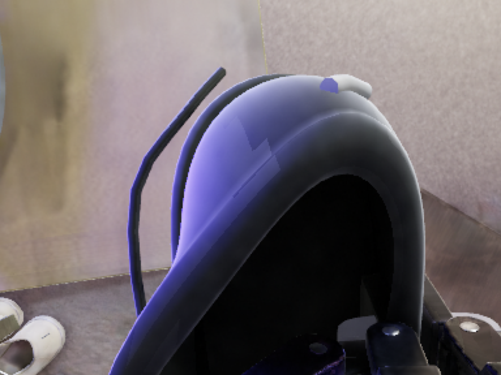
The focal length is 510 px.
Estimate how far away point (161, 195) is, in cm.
25.9
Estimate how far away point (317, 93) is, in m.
0.106
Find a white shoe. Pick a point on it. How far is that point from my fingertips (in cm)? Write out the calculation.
Where the fingertips would meet: at (390, 304), depth ≈ 16.9 cm
White shoe: at (25, 356), depth ≈ 107.9 cm
Forward = object depth - fingertip depth = 107.9 - 16.9 = 91.0 cm
Right of the fingertips ≈ -59.8 cm
Down from the fingertips ≈ 23.5 cm
Distance = √(forward² + right² + down²) = √(91.0² + (-59.8)² + 23.5²) = 111.4 cm
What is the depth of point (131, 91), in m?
0.254
